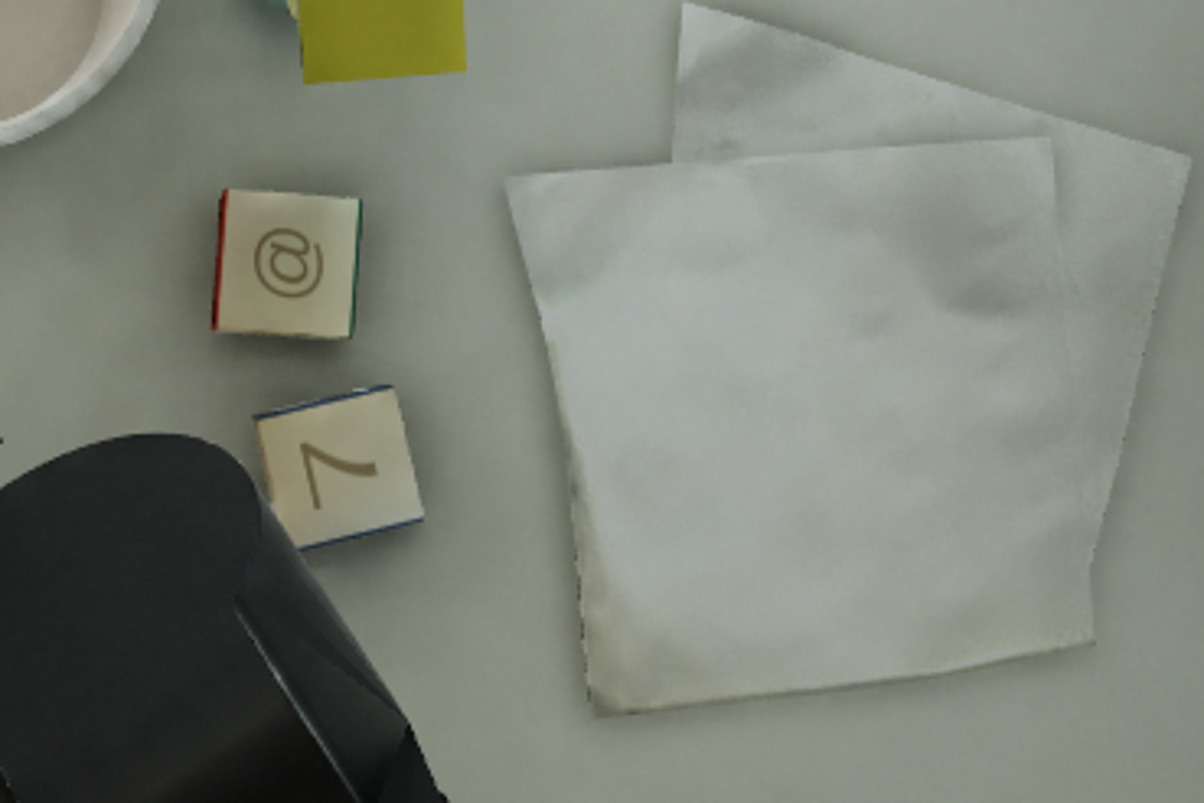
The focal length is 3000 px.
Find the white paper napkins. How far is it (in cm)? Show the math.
Location: (908, 504)
Opposite edges: (832, 46), (905, 681)
Apparent size = √((905 − 832)² + (681 − 46)²) = 639 px
Real size ≈ 14.5 cm
Depth = focal length × real size ÷ apparent size = 3000 × 14.5 ÷ 639 = 68.1 cm
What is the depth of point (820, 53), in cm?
68.6
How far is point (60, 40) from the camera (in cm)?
66.3
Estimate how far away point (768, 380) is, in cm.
68.0
